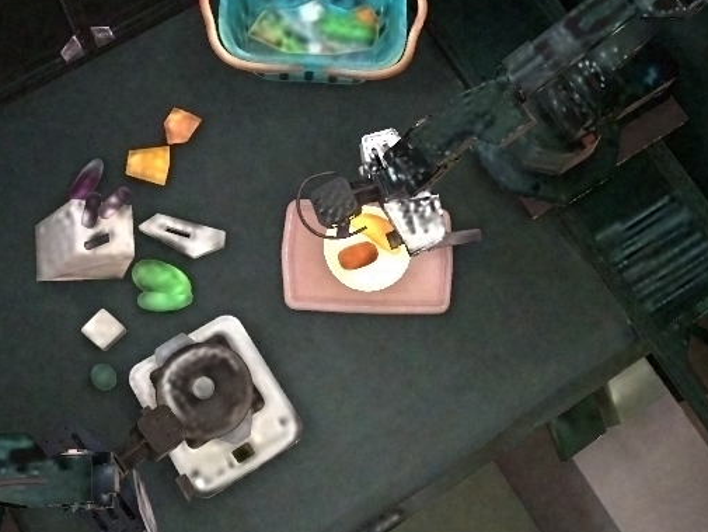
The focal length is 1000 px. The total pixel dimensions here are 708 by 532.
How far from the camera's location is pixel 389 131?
46.33 inches

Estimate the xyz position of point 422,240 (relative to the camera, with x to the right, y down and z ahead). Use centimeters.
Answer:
(7.7, -2.8, 112.4)

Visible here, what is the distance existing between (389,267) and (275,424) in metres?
0.257

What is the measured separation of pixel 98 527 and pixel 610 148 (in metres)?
0.817

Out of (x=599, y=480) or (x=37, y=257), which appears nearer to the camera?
(x=37, y=257)

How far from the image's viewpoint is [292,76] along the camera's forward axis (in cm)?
136.5

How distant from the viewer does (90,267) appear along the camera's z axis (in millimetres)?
1237

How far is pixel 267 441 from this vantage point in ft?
4.039

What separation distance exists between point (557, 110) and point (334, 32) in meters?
0.327

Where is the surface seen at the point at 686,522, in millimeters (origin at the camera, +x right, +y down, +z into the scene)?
(505, 390, 1548)

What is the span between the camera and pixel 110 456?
1.031 m

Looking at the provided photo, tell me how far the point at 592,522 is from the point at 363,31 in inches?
34.31

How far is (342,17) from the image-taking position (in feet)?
4.559

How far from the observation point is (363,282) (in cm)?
132.1

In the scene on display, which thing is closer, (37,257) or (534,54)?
(534,54)

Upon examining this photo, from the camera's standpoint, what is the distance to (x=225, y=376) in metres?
1.197

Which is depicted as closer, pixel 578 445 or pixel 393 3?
pixel 393 3
